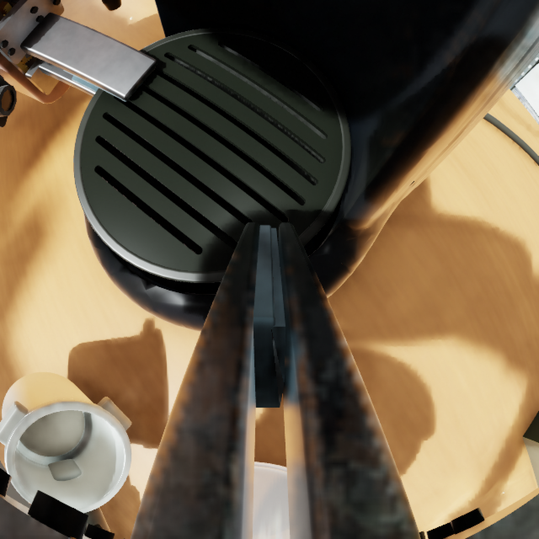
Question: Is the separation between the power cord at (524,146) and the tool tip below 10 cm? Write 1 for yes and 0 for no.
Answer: 0

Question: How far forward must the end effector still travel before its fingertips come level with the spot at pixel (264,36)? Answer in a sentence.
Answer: Measured along the approach axis, the fingertips are short of the spot at pixel (264,36) by 6.5 cm.

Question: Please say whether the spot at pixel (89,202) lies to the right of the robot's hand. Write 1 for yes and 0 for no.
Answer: 0

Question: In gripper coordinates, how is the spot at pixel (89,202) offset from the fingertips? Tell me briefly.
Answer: You'd move 7.3 cm left, 1.6 cm up and 2.3 cm forward.

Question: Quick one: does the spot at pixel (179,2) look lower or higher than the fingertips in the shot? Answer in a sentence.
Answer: The spot at pixel (179,2) is higher in the shot.

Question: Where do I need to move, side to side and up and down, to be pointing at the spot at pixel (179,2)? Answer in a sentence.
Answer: Before approaching the spot at pixel (179,2), the arm must first move 3.9 cm left and 10.5 cm up.

